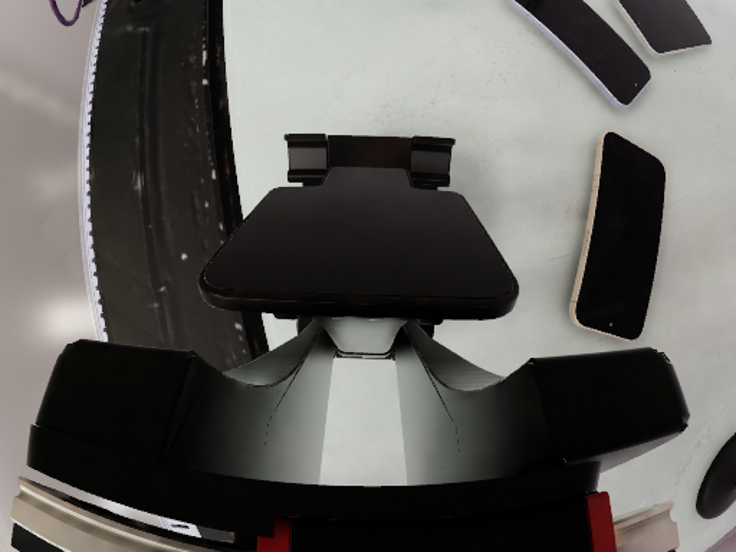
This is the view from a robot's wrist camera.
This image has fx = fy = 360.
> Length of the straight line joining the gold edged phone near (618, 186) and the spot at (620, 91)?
8.2 centimeters
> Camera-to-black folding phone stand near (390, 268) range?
6.9 centimeters
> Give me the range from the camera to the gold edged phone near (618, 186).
21.1 centimeters
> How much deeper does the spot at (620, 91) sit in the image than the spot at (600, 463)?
18.3 centimeters
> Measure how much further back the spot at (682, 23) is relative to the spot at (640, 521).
18.2 centimeters
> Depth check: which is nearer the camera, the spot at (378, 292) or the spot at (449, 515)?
the spot at (449, 515)
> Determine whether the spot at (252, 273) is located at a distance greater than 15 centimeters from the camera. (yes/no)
no
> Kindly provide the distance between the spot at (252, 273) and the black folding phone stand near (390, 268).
2.6 centimeters
